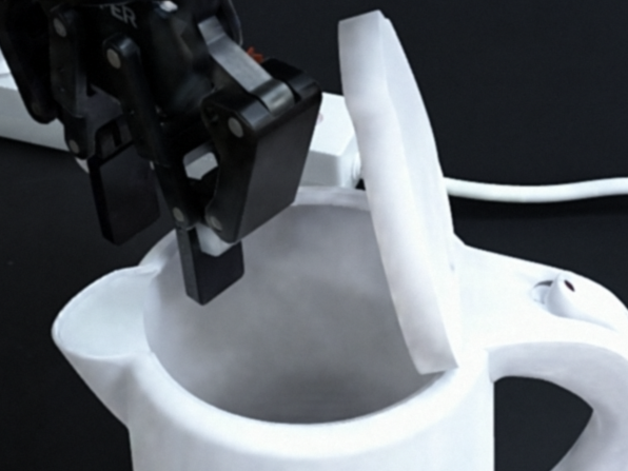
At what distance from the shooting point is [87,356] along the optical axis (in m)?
0.459

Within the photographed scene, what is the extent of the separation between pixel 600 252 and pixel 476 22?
21.3cm

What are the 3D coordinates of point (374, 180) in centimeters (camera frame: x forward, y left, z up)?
(38.9, -1.6, 1.5)

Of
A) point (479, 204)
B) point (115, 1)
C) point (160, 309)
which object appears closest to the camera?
point (115, 1)

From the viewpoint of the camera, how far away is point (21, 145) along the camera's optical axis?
82.5 centimetres

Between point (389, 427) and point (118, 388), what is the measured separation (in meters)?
0.094

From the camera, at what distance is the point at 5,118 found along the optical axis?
816 mm

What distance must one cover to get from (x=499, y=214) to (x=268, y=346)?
228 mm

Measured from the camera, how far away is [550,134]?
80.7 cm

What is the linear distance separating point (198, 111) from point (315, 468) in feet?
0.379

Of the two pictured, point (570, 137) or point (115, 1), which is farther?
point (570, 137)

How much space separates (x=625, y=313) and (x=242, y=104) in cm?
16.1

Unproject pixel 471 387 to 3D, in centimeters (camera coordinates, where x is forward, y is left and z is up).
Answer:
(44.8, -4.9, -4.7)

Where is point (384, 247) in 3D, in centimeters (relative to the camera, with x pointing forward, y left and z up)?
(39.1, -1.9, -0.3)

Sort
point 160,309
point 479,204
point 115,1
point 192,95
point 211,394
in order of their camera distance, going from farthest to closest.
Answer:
1. point 479,204
2. point 211,394
3. point 160,309
4. point 192,95
5. point 115,1

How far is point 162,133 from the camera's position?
0.436 meters

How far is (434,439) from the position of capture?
44.3 cm

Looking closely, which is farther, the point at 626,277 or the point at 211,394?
the point at 626,277

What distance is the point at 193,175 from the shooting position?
79.1 cm

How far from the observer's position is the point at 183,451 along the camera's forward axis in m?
0.445

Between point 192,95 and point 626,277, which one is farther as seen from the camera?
point 626,277

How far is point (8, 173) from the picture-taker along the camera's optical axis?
2.649 ft

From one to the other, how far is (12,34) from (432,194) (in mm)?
159
